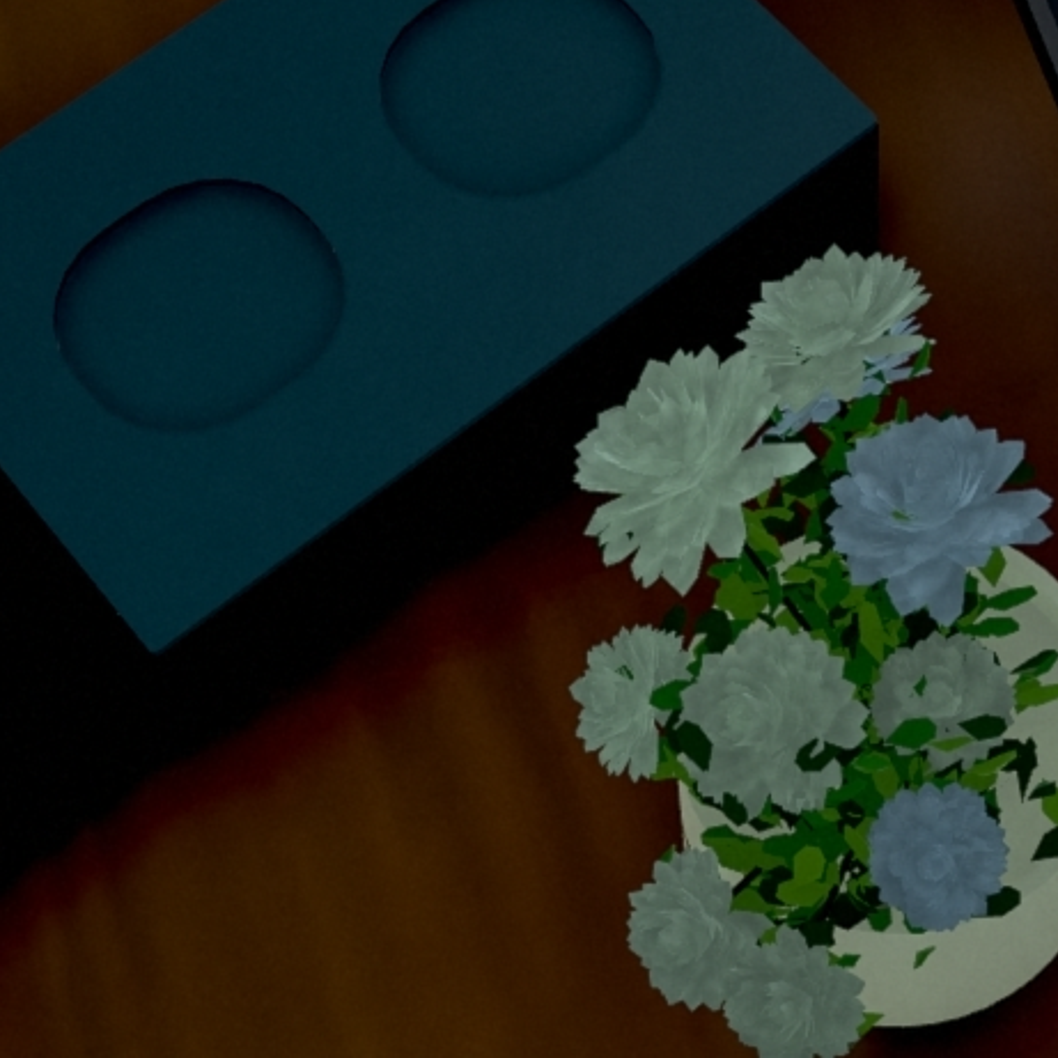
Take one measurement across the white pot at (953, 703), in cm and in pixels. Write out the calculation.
True span ≈ 12.1 cm
Edge pixels: (576, 735), (1055, 578)
Apparent span = √((1055 - 576)² + (735 - 578)²) = 504 px
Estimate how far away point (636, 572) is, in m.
0.623
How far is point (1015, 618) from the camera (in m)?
0.693
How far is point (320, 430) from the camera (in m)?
0.730
